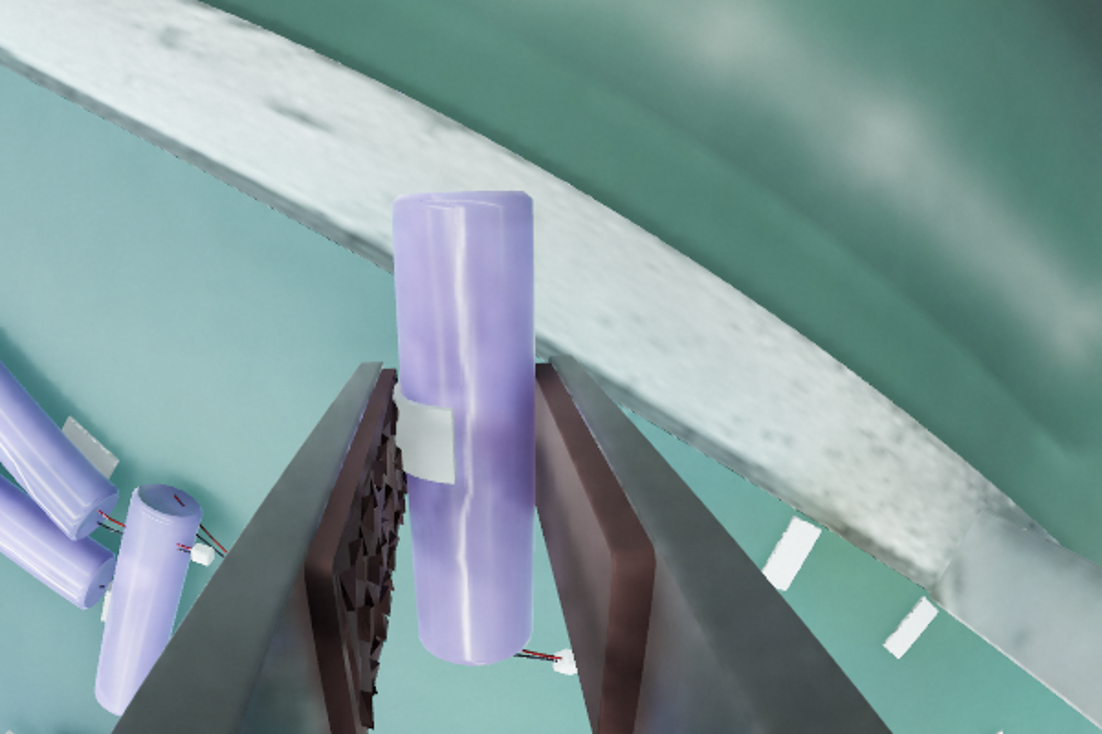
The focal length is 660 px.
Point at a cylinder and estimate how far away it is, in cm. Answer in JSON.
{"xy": [490, 435], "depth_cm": 8.2}
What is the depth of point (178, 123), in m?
0.144
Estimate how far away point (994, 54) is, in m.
0.164
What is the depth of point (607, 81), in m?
0.170
